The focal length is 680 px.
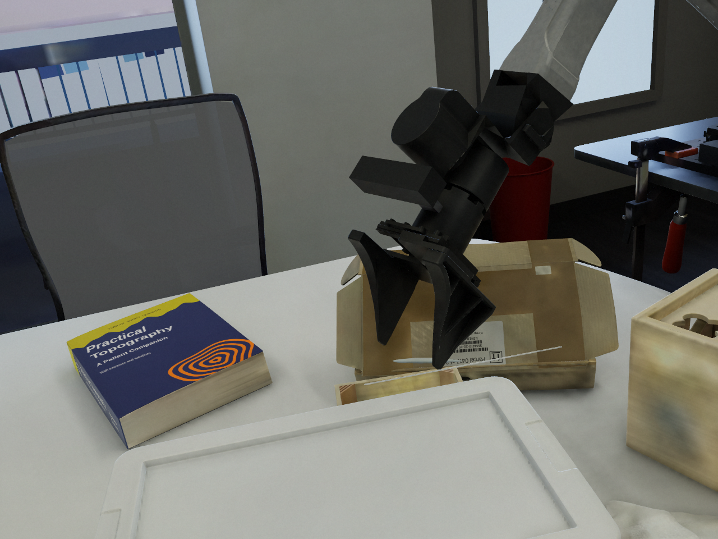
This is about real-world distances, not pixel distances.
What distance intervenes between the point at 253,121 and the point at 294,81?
0.629 ft

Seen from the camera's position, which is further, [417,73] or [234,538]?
[417,73]

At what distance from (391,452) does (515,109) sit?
337mm

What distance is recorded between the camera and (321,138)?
2389mm

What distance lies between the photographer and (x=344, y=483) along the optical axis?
1.630ft

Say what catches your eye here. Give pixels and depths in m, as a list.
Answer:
- blue book (168, 349): 0.862 m

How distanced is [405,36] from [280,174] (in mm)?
645

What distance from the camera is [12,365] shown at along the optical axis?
0.97 metres

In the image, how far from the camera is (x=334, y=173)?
2.45 meters

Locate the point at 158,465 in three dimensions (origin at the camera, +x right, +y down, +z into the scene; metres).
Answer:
(-0.159, 0.155, 0.540)

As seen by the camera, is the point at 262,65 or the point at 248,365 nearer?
the point at 248,365

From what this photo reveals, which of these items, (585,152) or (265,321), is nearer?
(265,321)

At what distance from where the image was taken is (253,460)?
0.53 m

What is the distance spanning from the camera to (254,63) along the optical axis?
7.314ft

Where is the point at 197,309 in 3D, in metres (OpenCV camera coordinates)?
(-0.226, 0.056, 0.959)

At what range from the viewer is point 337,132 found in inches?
94.60

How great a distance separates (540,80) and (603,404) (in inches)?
13.70

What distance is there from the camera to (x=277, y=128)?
2.33 metres
